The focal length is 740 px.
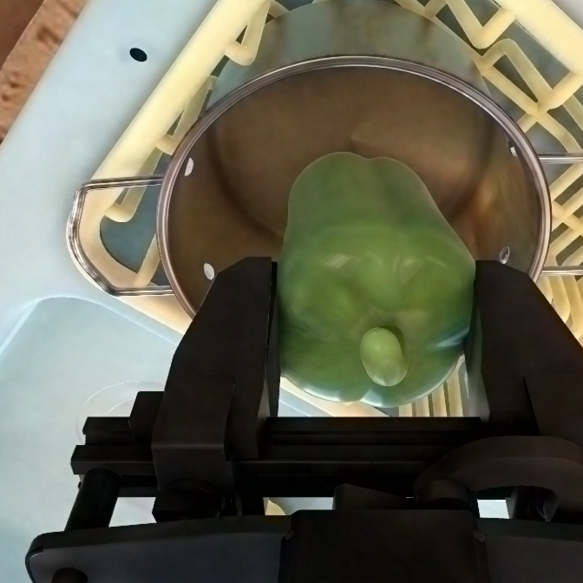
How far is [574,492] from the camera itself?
4.29 inches

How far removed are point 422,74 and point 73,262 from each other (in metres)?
0.12

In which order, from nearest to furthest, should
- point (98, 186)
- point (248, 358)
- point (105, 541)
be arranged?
point (105, 541), point (248, 358), point (98, 186)

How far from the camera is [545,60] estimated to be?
225mm

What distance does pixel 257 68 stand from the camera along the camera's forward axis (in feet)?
0.58

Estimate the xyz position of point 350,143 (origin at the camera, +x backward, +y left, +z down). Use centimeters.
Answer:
(-23.5, -1.9, -4.8)

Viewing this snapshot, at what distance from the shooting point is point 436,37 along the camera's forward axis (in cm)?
19.2

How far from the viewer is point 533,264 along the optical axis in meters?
0.19

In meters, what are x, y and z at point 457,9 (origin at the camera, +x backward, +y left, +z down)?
(-0.185, -0.043, -0.073)

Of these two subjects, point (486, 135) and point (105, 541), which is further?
point (486, 135)

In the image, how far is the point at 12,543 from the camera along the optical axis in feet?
1.24

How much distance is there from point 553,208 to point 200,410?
0.518ft

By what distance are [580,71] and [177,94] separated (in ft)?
0.31

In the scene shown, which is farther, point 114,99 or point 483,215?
point 483,215

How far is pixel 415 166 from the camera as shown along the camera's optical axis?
0.24 metres

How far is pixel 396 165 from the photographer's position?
0.585 ft

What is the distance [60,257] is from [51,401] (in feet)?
0.45

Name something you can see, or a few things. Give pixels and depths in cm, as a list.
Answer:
- green bell pepper (343, 233): 14.3 cm
